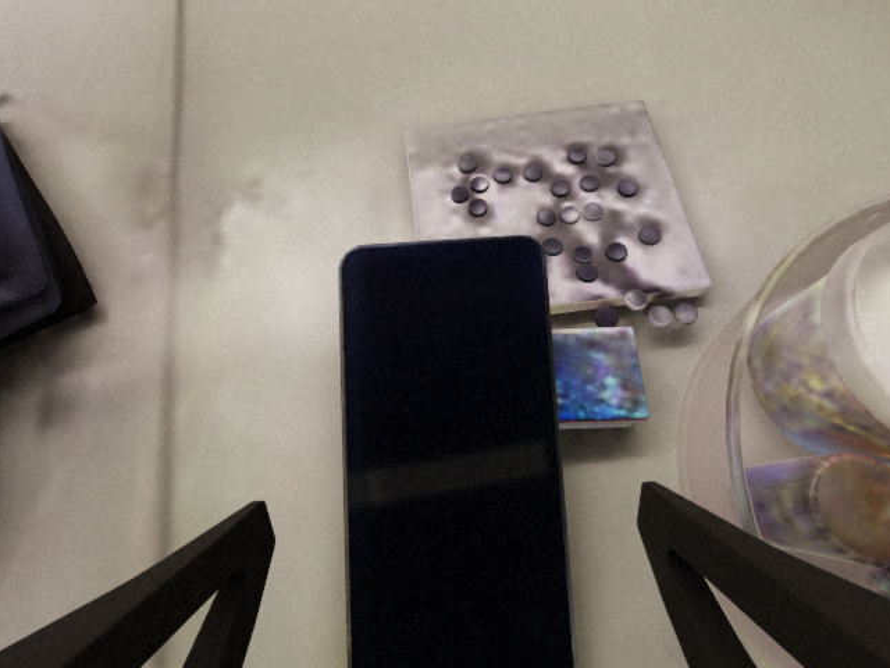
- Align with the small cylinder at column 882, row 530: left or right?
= right
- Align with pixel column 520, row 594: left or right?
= right
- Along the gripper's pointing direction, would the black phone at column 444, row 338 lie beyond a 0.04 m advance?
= yes
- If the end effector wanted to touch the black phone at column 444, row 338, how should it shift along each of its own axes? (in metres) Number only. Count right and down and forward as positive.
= [-0.002, -0.022, 0.058]
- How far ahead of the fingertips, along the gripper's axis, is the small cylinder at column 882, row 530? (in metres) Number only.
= 0.008
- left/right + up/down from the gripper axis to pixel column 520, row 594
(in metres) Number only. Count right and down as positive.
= [0.023, 0.052]
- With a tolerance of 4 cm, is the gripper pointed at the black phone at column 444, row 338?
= yes
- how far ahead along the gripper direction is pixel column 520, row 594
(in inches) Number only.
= 0.7
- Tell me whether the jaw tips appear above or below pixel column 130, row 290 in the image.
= below
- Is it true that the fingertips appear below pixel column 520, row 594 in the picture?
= no
